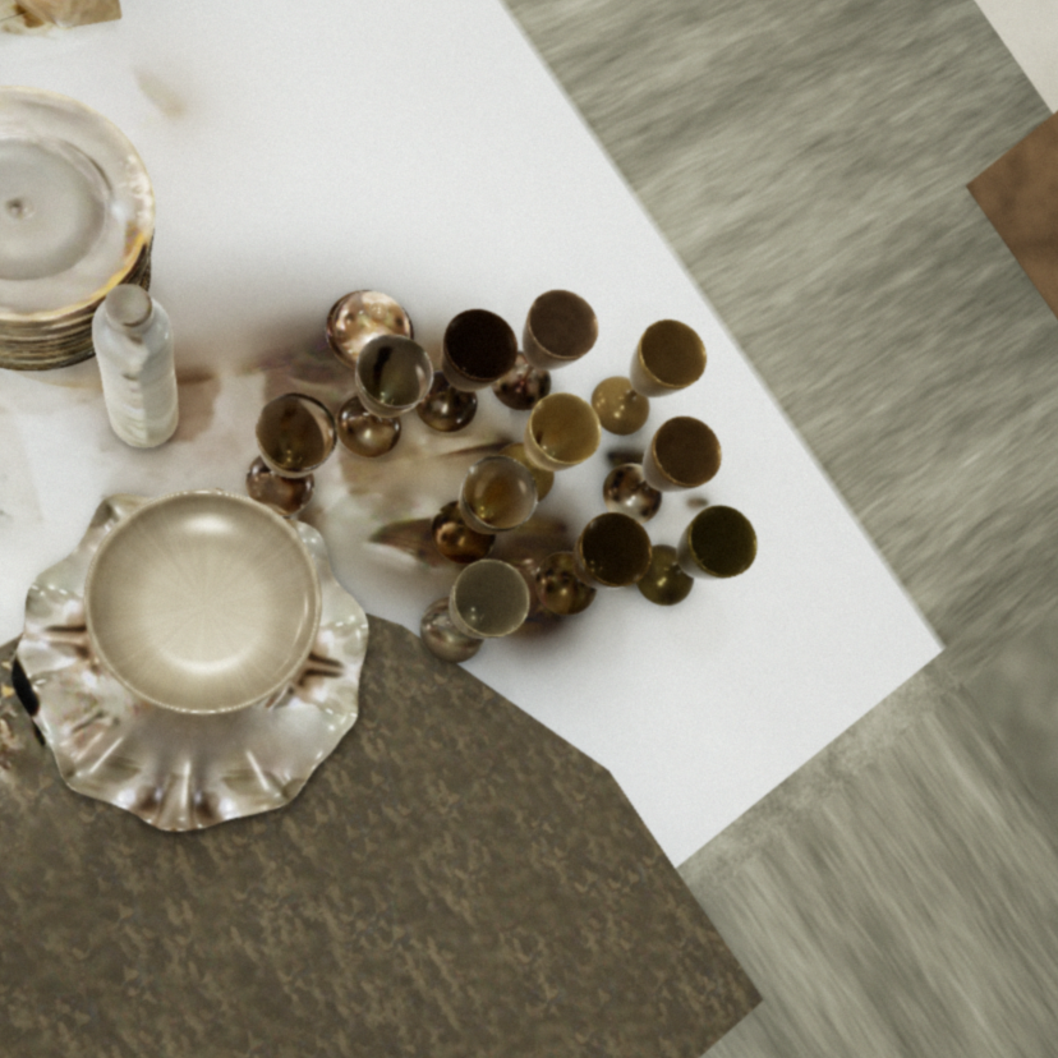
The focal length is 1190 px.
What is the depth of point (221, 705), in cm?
110.9
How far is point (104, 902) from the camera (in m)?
1.325
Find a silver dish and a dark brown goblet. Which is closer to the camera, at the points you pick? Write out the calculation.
Silver dish: at (171, 648), depth ≈ 112.2 cm
Dark brown goblet: at (299, 435), depth ≈ 138.7 cm
Compare the depths: 112.2 < 138.7
Answer: silver dish
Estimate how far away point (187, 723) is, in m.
1.324
